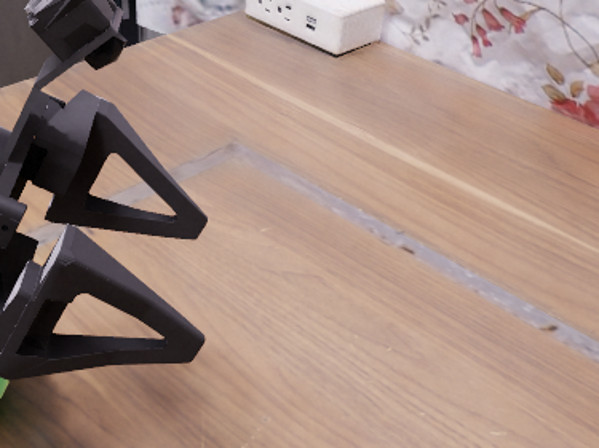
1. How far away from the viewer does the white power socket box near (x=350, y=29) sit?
Somewhere near 86.8 cm.
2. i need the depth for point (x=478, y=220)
Approximately 65.9 cm.
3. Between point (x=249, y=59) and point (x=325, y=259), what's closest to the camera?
Point (x=325, y=259) is closest.
